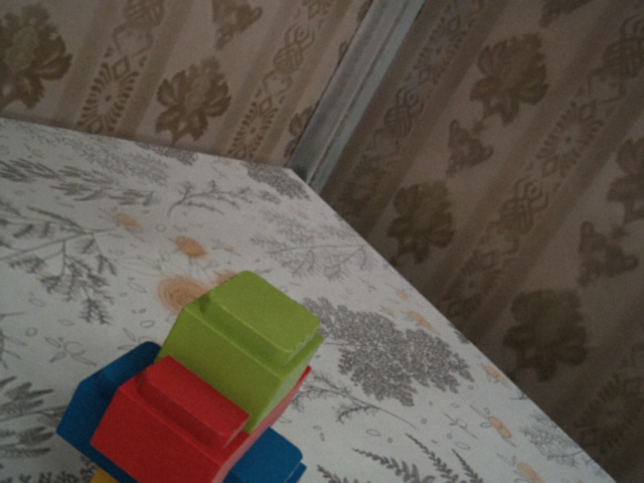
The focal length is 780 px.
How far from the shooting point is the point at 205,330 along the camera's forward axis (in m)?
0.196

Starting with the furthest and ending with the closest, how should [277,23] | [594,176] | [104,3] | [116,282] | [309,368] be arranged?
[277,23] > [594,176] > [104,3] > [116,282] > [309,368]

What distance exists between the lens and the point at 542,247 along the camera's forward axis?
0.582 metres

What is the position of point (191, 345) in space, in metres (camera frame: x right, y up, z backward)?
(-0.033, -0.026, -0.199)

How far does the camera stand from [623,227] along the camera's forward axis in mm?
544

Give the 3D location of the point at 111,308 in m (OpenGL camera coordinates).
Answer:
(-0.095, -0.030, -0.353)

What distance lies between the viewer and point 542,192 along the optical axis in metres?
0.584

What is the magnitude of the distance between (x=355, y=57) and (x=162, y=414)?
1.676 ft

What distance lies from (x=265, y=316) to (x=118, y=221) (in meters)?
0.243

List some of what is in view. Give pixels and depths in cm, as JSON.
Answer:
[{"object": "long red toy brick", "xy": [187, 430], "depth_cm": 18.8}]

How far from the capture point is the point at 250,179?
0.580 metres

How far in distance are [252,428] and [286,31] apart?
46.8 centimetres

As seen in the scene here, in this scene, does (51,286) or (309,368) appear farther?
(51,286)

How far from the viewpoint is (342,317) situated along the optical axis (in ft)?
1.520

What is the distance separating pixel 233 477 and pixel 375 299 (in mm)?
310

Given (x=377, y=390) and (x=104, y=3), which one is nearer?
(x=377, y=390)

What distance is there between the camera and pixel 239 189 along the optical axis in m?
0.553

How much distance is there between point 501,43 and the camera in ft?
2.011
